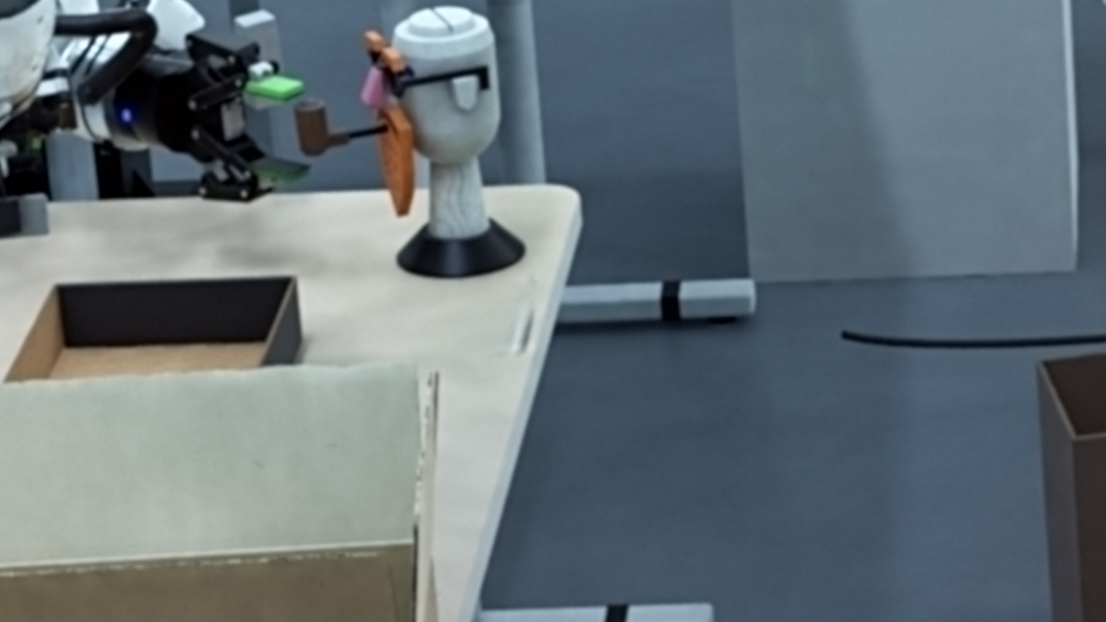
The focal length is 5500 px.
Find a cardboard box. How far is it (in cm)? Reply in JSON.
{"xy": [218, 541], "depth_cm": 360.3}
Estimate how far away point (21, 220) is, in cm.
377.7
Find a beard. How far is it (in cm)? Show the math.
Pixel: (401, 148)
Opposite edges: (391, 103), (403, 216)
Apparent span = √((403 − 391)² + (216 − 103)²) = 114 px
True span ≈ 9.2 cm
Depth = focal length × true span ÷ apparent span = 5500 × 9.2 ÷ 114 = 443.9 cm
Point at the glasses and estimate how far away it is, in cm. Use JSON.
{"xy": [386, 53], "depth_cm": 427.9}
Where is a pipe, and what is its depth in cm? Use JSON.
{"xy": [315, 129], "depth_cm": 429.4}
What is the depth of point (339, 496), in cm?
359.6
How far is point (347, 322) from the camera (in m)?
4.26
